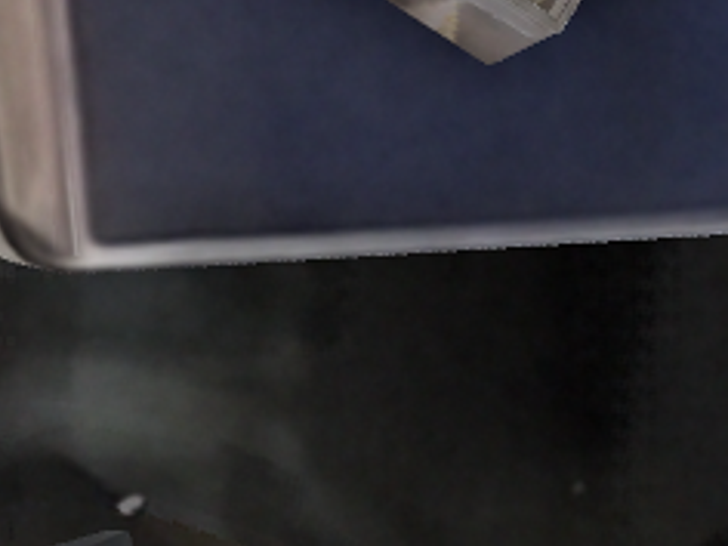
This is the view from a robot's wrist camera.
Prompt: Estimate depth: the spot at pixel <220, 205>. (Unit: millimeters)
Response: 188 mm

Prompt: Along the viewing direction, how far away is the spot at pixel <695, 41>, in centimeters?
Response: 19.7 cm

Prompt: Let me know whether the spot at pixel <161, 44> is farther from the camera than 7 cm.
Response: yes

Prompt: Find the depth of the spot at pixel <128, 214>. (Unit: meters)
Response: 0.186 m

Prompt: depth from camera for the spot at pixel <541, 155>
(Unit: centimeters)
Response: 19.5 cm

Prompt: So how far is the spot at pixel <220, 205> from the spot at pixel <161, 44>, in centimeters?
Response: 2.7 cm

